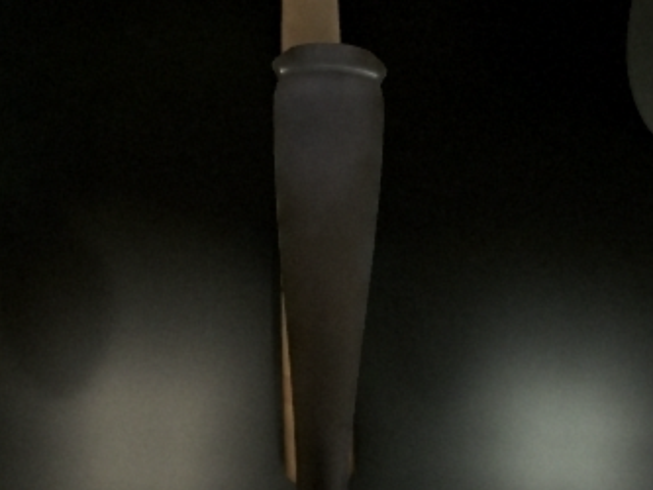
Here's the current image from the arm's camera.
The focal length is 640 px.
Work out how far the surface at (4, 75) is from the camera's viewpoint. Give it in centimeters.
About 18.3cm.

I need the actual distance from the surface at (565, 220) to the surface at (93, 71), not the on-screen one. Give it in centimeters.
About 15.7cm.

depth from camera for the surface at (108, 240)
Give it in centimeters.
About 19.3cm.

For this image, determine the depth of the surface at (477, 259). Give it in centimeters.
About 19.9cm.

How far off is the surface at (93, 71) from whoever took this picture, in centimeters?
About 18.5cm.

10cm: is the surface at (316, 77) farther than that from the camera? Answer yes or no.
No.

